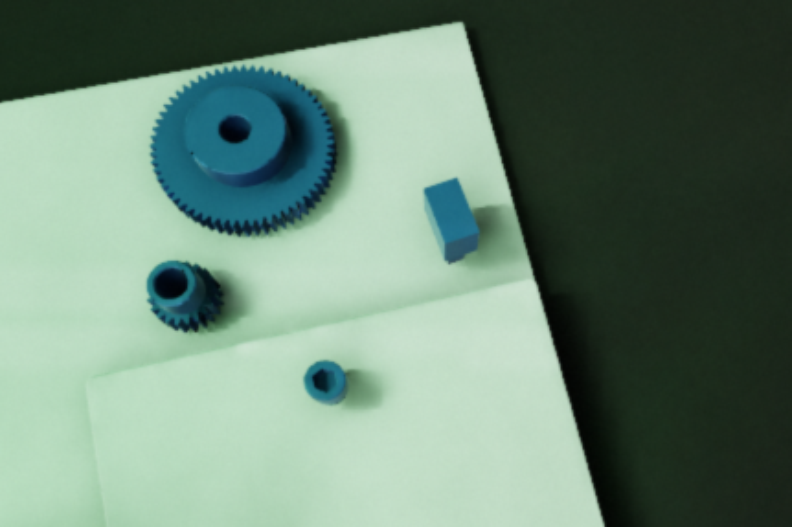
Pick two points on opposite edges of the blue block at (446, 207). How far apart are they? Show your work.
True size ≈ 2.6 cm
Endpoints: (436, 183), (465, 254)
Size in the image = √((465 − 436)² + (254 − 183)²) = 77 px
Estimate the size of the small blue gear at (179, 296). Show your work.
True size ≈ 2.3 cm
Endpoints: (148, 296), (221, 296)
Size in the image = 221 − 148 = 73 px
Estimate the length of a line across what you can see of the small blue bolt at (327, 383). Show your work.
True size ≈ 1.4 cm
Endpoints: (310, 366), (343, 399)
Size in the image = √((343 − 310)² + (399 − 366)²) = 47 px
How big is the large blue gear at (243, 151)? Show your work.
True size ≈ 6.2 cm
Endpoints: (161, 184), (328, 117)
Size in the image = √((328 − 161)² + (184 − 117)²) = 180 px
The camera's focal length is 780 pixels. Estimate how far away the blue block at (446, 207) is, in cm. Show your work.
Depth = focal length × true size / size in the image = 780 × 2.6 / 77 = 26.3 cm
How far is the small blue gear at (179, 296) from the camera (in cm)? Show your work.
Depth = focal length × true size / size in the image = 780 × 2.3 / 73 = 24.6 cm
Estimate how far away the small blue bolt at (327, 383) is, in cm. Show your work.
Depth = focal length × true size / size in the image = 780 × 1.4 / 47 = 23.2 cm
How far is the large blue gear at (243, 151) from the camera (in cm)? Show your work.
Depth = focal length × true size / size in the image = 780 × 6.2 / 180 = 26.9 cm
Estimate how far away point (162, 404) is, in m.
0.25
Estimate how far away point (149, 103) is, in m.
0.29
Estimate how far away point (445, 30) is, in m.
0.30
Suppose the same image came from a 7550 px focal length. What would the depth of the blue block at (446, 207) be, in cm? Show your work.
Depth = focal length × true size / size in the image = 7550 × 2.6 / 77 = 254.9 cm
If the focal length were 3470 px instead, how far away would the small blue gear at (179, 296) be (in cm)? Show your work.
Depth = focal length × true size / size in the image = 3470 × 2.3 / 73 = 109.3 cm
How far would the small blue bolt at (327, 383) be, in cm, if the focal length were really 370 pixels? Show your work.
Depth = focal length × true size / size in the image = 370 × 1.4 / 47 = 11.0 cm
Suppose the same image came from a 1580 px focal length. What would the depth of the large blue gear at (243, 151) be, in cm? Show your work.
Depth = focal length × true size / size in the image = 1580 × 6.2 / 180 = 54.4 cm
